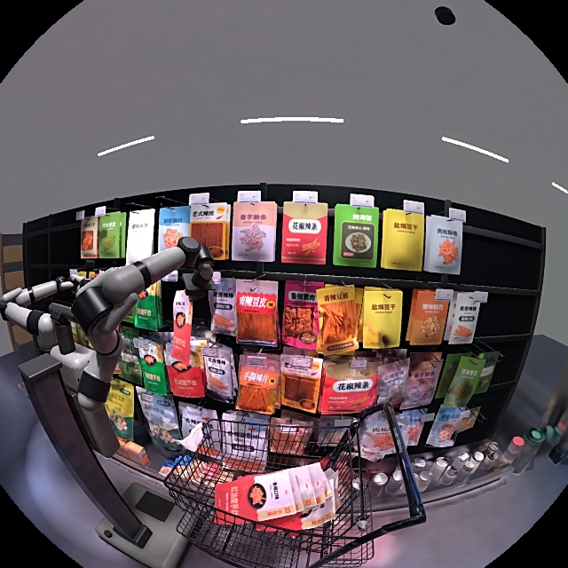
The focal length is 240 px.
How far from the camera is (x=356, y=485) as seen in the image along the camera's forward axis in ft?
3.04

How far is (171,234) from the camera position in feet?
3.20

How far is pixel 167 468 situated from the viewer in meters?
1.04

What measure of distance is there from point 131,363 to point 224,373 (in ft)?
1.94

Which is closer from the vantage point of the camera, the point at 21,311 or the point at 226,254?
the point at 21,311

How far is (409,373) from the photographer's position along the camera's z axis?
93.4 centimetres

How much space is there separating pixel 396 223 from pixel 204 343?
1001mm

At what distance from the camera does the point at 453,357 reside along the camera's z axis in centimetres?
93.5

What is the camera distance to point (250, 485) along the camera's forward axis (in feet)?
1.89

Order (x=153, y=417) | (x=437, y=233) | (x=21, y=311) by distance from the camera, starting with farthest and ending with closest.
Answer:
(x=153, y=417) → (x=437, y=233) → (x=21, y=311)

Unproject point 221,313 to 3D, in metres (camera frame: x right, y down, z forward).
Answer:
(-0.275, 0.131, 1.022)

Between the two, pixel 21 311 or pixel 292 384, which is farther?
pixel 292 384

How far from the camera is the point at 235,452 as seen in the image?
100.4 cm

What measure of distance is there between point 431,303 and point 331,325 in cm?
43.9

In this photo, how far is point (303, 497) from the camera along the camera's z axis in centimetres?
52.2

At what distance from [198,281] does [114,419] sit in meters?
1.23

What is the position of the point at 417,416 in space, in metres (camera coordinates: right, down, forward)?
(0.712, 0.707, 1.001)
